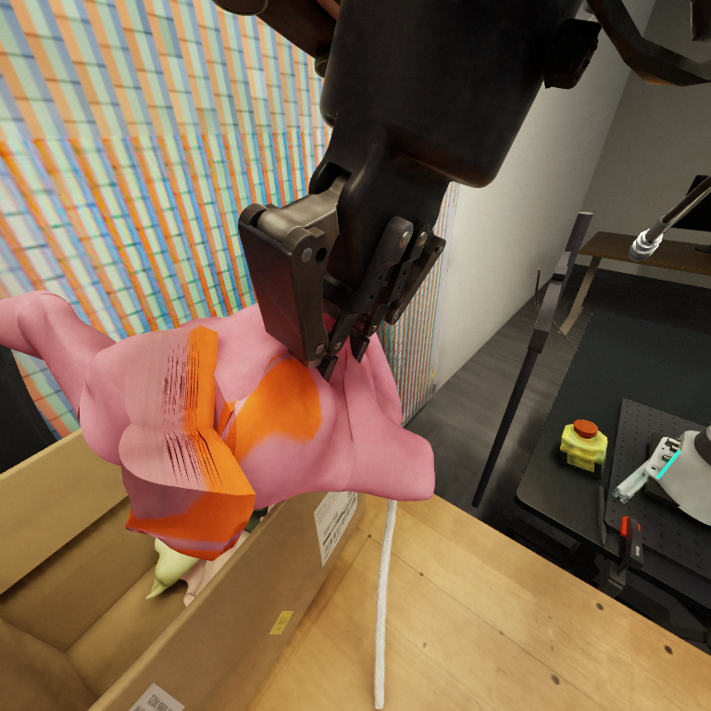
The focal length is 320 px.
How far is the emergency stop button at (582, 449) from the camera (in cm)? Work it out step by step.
True size ≈ 12.0 cm
Edges: (577, 472), (590, 421)
Size in the image = √((590 - 577)² + (472 - 421)²) = 53 px
Distance = focal length · true size / size in the image = 320 · 12.0 / 53 = 72.5 cm
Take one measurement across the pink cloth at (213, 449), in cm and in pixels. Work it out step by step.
True size ≈ 10.8 cm
Edges: (207, 560), (222, 317)
Size in the image = √((222 - 207)² + (560 - 317)²) = 243 px
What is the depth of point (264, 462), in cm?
13.3
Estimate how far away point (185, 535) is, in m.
0.10
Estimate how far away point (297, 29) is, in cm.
14.5
